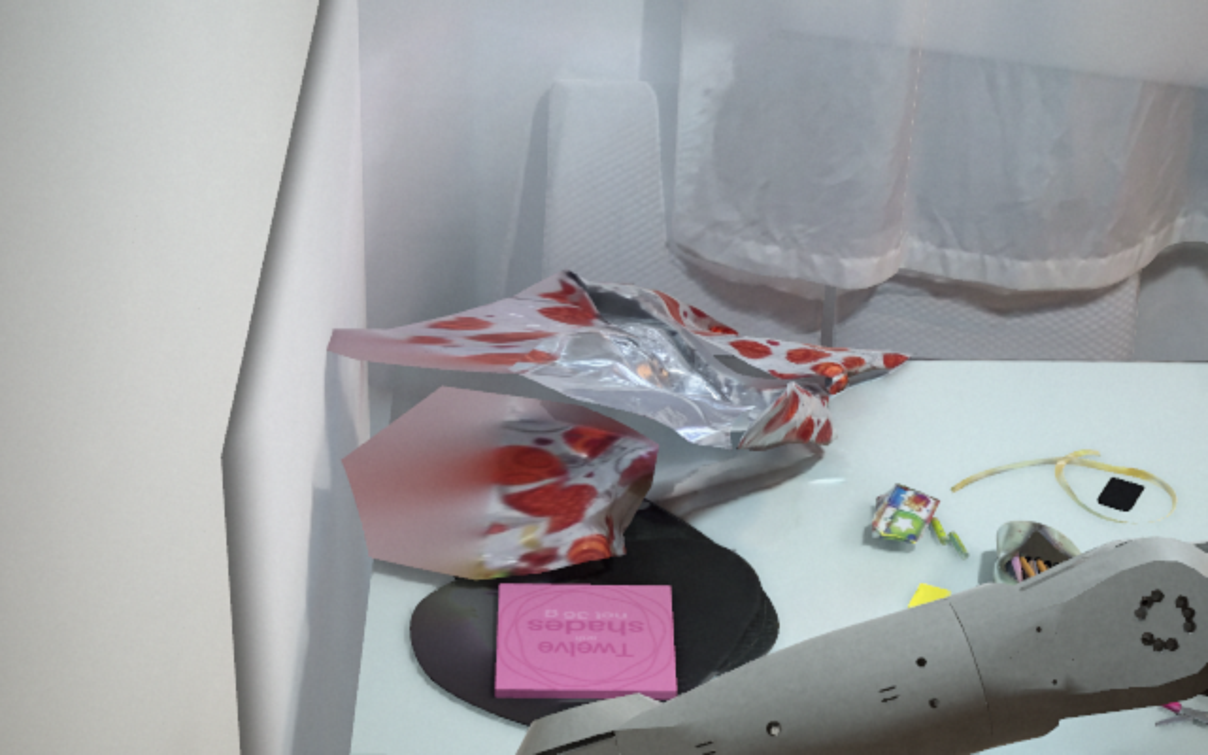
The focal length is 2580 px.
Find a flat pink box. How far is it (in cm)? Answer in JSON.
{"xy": [546, 631], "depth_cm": 278.2}
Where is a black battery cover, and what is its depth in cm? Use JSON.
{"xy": [1122, 491], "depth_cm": 306.6}
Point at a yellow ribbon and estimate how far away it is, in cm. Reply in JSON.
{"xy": [1157, 482], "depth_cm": 308.4}
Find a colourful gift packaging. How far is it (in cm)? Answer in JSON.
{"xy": [906, 525], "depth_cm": 295.1}
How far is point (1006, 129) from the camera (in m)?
3.486
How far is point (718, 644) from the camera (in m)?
2.790
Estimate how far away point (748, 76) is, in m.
3.458
